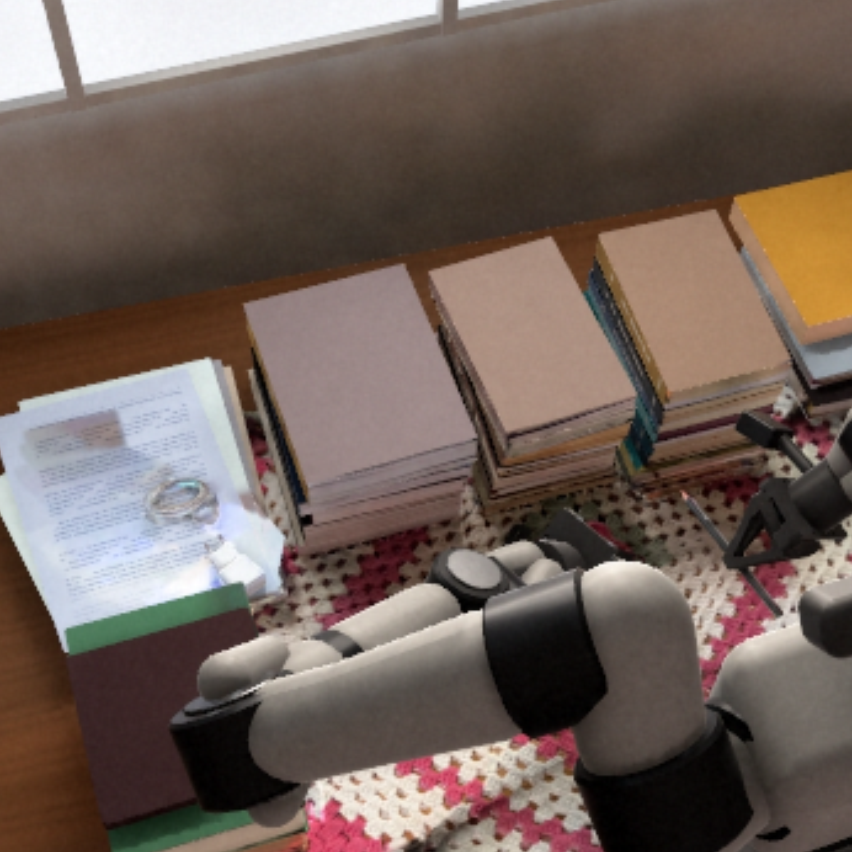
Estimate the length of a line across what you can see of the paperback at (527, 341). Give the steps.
Real size ≈ 14.2 cm
Edge pixels: (470, 370), (590, 310)
Size in the image = √((590 − 470)² + (370 − 310)²) = 134 px
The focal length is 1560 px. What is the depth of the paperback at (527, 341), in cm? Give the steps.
Depth = focal length × real size / size in the image = 1560 × 14.2 / 134 = 165.3 cm
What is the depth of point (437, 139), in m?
1.866
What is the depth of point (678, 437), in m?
1.633
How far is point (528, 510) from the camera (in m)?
1.667
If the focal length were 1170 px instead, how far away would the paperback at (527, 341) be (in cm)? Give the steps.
Depth = focal length × real size / size in the image = 1170 × 14.2 / 134 = 124.0 cm
